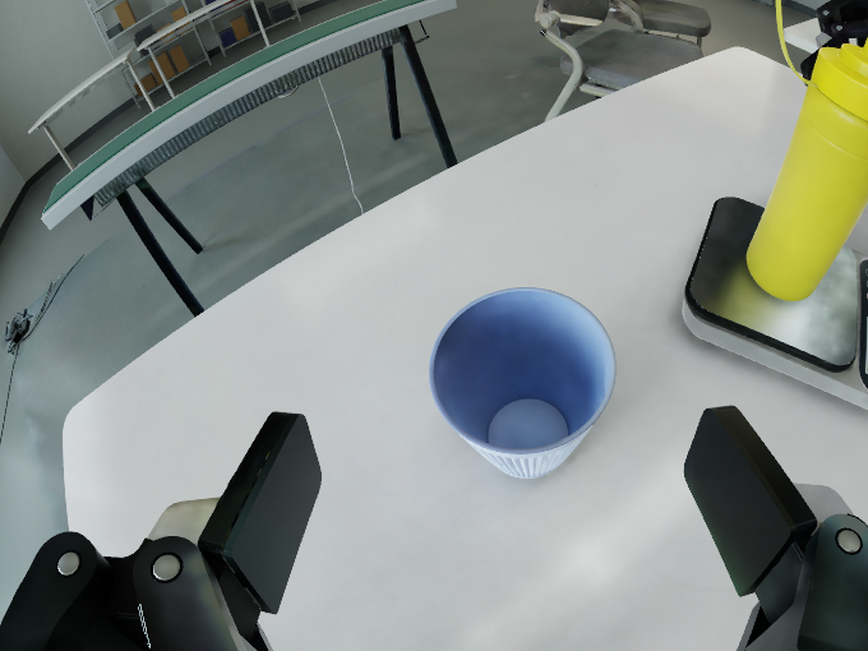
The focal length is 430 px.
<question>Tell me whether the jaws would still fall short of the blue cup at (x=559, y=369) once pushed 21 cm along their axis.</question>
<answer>no</answer>
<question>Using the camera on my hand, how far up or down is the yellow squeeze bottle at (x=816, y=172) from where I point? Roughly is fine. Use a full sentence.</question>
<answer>In the gripper frame, the vertical correction needed to align with the yellow squeeze bottle at (x=816, y=172) is 6 cm up.</answer>
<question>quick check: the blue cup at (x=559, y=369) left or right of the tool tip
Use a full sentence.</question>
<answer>To center on the blue cup at (x=559, y=369), the arm must translate right.</answer>
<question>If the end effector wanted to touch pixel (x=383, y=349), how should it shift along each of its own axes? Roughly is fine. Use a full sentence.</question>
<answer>Measured from the fingertips in the end effector's frame, pixel (x=383, y=349) lies 8 cm left, 10 cm down and 20 cm forward.</answer>
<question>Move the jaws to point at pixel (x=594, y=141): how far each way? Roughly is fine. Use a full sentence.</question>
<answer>Aiming the tool tip at pixel (x=594, y=141) without moving forward requires 13 cm right and 5 cm up.</answer>
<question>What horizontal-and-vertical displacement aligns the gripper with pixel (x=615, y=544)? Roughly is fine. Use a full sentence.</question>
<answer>You point straight at pixel (x=615, y=544) after moving 8 cm right and 16 cm down.</answer>
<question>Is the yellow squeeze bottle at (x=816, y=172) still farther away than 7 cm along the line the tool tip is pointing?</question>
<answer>yes</answer>
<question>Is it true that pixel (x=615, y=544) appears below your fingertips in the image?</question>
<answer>Yes.</answer>
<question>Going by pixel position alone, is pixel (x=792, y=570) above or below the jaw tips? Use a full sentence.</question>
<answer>Pixel (x=792, y=570) appears below the jaw tips in the photo.</answer>
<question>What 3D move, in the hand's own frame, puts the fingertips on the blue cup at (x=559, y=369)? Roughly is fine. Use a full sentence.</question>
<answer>Measured from the fingertips in the gripper frame, the blue cup at (x=559, y=369) lies 4 cm right, 7 cm down and 13 cm forward.</answer>
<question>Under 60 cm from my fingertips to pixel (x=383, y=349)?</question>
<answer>yes</answer>
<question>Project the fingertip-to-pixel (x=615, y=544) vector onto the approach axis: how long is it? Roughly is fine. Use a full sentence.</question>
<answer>The forward distance from the fingertips along the approach axis to pixel (x=615, y=544) is 6 cm.</answer>
